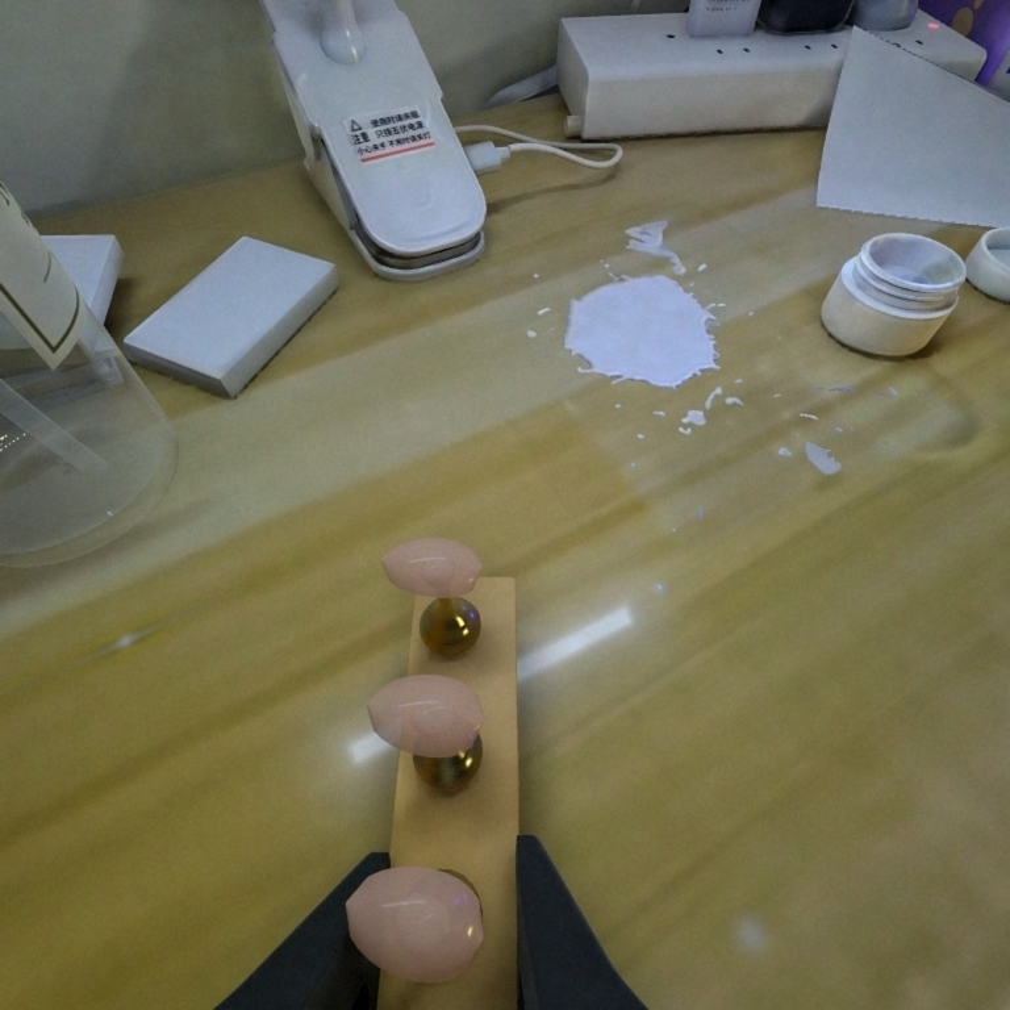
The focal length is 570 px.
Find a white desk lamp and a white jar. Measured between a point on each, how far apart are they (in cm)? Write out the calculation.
White desk lamp: at (371, 119), depth: about 20.0 cm
White jar: at (926, 282), depth: about 18.3 cm
Difference across the image: about 19.5 cm
Depth difference = 20.0 - 18.3 = 1.7 cm
Distance = sqrt(difference across the image^2 + depth difference^2) = sqrt(19.5^2 + 1.7^2) = 19.6 cm
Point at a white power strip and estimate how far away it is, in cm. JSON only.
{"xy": [654, 74], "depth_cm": 24.9}
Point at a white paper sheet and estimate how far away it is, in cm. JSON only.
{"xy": [939, 166], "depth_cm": 24.8}
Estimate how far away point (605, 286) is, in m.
0.205
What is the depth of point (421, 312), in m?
0.198
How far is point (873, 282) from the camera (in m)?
0.172
